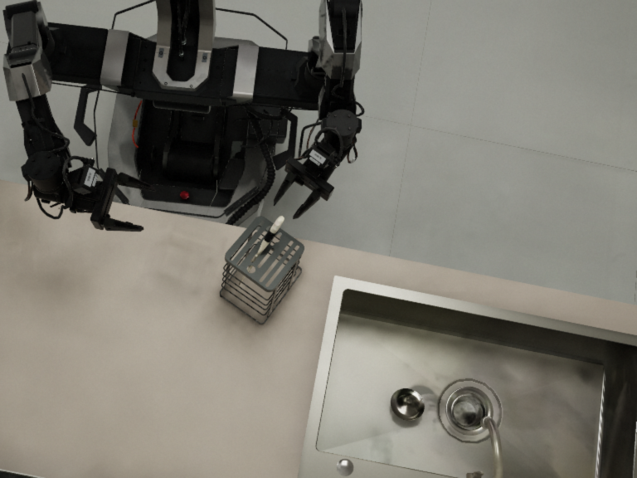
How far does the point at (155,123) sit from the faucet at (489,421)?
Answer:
Around 1.50 m.
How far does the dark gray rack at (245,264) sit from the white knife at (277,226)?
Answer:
Around 0.11 m.
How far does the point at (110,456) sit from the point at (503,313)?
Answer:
Around 0.88 m.
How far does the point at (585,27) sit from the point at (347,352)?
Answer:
Around 1.68 m.
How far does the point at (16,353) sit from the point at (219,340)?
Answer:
Around 0.42 m.
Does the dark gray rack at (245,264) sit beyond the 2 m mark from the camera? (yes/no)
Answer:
No.
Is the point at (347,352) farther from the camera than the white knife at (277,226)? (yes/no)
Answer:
Yes.
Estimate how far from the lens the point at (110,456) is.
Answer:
Around 1.80 m.
